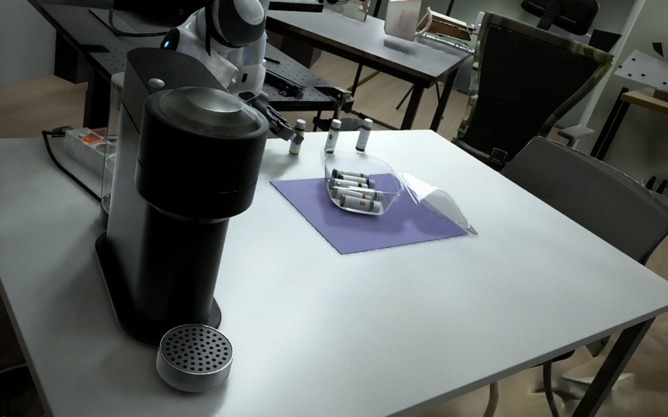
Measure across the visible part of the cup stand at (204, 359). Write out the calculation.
Actual size ≈ 8.5 cm
Opposite edges: (158, 351), (231, 364)
Size in the image = √((231 − 158)² + (364 − 351)²) = 74 px
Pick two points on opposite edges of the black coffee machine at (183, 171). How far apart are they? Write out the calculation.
Actual size ≈ 36.7 cm
Opposite edges: (153, 345), (202, 62)
Size in the image = √((202 − 153)² + (345 − 62)²) = 287 px
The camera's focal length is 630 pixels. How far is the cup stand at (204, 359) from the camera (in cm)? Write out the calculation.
Depth = focal length × actual size ÷ size in the image = 630 × 8.5 ÷ 74 = 72.4 cm
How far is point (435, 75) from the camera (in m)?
2.54
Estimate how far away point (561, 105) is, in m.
2.34
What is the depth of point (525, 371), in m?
2.19
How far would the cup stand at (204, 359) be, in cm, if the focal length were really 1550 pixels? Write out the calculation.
Depth = focal length × actual size ÷ size in the image = 1550 × 8.5 ÷ 74 = 178.0 cm
